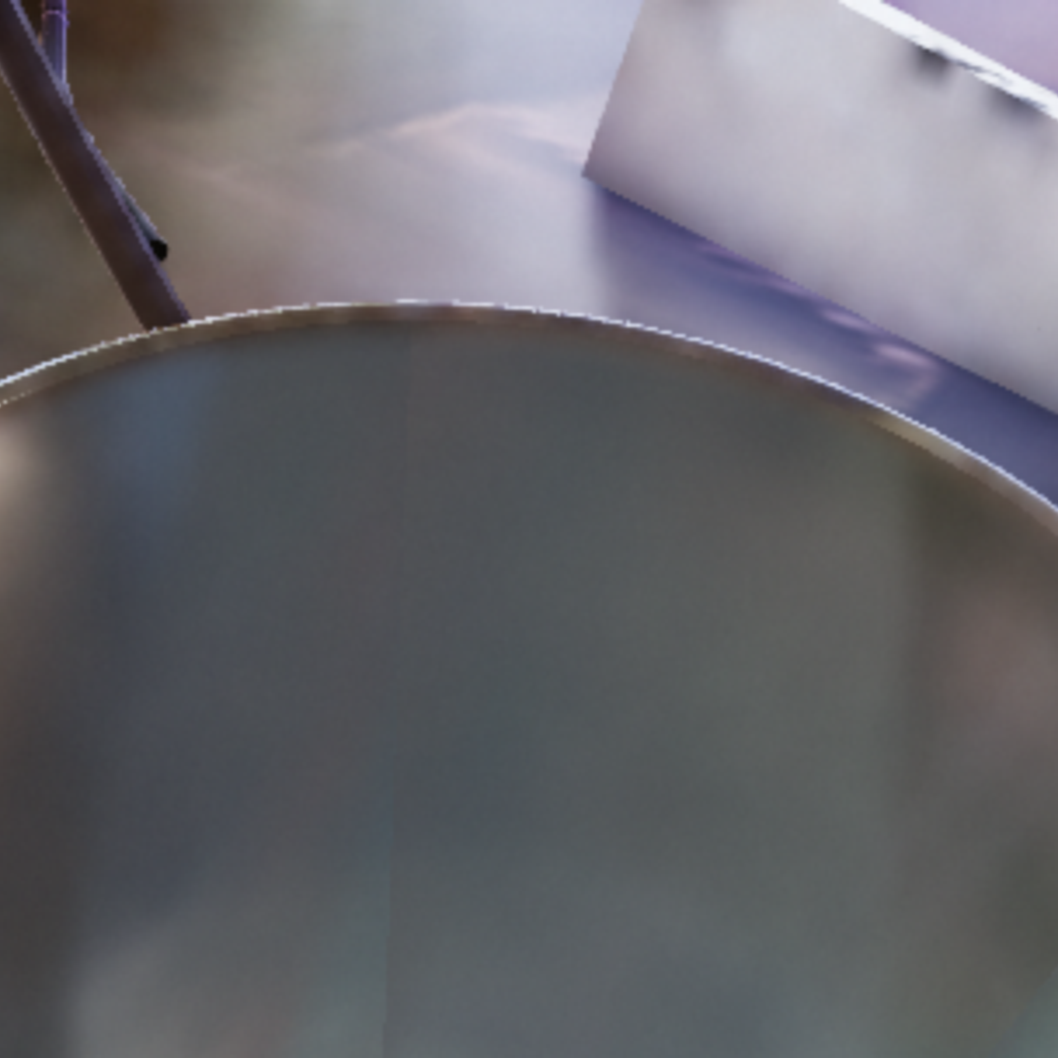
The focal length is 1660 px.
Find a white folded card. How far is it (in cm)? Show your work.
Position in the image: (809, 165)
Edge pixels: (840, 306), (970, 49)
Span in pixels = √((970 − 840)² + (306 − 49)²) = 288 px
Physical span ≈ 3.9 cm
Distance = focal length × physical span ÷ span in pixels = 1660 × 3.9 ÷ 288 = 22.5 cm
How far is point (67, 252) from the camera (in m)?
0.23
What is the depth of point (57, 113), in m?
0.13
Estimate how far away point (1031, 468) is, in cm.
22.3
